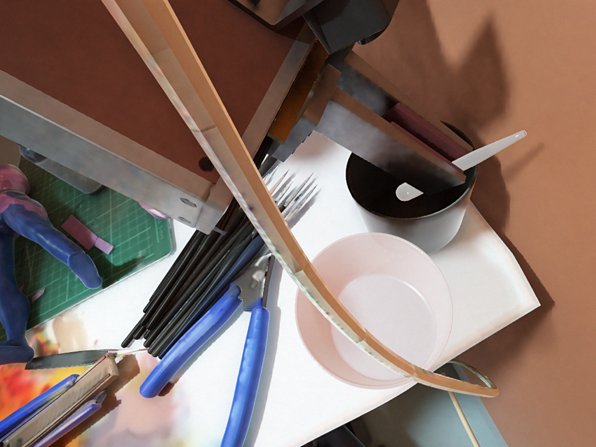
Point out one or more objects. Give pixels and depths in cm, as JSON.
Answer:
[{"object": "paintbrush", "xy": [223, 283], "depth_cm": 22.2}, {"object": "blue-handled pliers", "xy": [252, 293], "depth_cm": 21.2}, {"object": "white tapered stick", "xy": [497, 146], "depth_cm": 12.6}, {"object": "long curved strip", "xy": [183, 84], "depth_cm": 3.4}]

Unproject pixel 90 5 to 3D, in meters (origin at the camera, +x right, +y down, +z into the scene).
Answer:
(-0.055, -0.058, 0.083)

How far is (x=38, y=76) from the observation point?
0.248 feet

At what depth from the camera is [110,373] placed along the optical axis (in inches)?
8.50

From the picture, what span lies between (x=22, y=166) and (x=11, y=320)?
263mm

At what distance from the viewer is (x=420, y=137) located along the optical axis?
14.4 centimetres

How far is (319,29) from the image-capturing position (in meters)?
0.10

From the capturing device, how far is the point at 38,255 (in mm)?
326

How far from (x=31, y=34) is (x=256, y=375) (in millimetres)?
182

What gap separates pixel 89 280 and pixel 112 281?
1.9 centimetres

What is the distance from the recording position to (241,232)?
0.805 feet

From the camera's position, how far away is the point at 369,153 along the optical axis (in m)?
0.14

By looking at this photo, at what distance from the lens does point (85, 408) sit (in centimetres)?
21.4

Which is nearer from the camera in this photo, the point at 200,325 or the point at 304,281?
the point at 304,281

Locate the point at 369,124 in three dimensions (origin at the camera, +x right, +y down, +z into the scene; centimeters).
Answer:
(2.9, -4.0, 12.6)

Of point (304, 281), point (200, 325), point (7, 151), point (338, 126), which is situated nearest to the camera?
point (304, 281)

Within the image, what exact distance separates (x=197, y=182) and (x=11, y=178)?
1.326 feet

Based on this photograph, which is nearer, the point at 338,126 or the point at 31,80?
the point at 31,80
